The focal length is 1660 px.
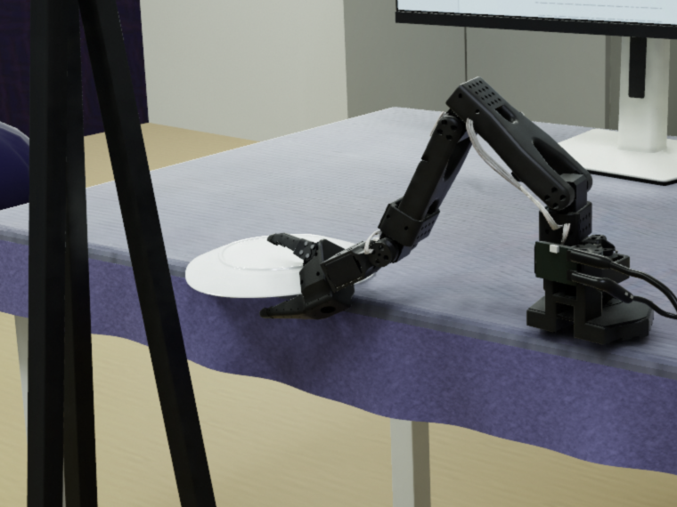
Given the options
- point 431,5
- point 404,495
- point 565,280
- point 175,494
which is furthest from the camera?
point 175,494

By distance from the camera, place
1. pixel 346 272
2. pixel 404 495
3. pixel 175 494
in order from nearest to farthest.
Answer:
pixel 346 272 < pixel 404 495 < pixel 175 494

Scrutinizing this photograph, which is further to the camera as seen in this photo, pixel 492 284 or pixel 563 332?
pixel 492 284

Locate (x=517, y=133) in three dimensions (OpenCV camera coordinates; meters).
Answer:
(0.156, -0.104, 1.448)

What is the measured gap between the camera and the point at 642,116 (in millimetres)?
2117

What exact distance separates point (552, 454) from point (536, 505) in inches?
9.14

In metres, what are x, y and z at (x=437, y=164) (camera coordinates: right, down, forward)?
(0.089, -0.079, 1.483)

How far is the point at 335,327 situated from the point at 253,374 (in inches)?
5.21

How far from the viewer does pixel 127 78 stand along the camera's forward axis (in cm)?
152.0

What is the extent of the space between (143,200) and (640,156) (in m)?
0.80

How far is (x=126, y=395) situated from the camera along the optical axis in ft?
11.37

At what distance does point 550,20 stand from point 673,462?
32.26 inches

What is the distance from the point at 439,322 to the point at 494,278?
127mm

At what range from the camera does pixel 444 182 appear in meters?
1.51

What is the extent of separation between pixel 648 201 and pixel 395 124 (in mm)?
581

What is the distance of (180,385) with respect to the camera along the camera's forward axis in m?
1.58

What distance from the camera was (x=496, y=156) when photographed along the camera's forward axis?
7.124 feet

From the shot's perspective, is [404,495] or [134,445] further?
[134,445]

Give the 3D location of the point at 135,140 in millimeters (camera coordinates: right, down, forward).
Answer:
(-187, -104, 1529)

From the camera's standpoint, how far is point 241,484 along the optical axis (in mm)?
2996

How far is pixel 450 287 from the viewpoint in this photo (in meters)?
1.62

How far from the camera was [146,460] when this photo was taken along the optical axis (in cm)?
312.1

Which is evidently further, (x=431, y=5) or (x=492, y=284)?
(x=431, y=5)
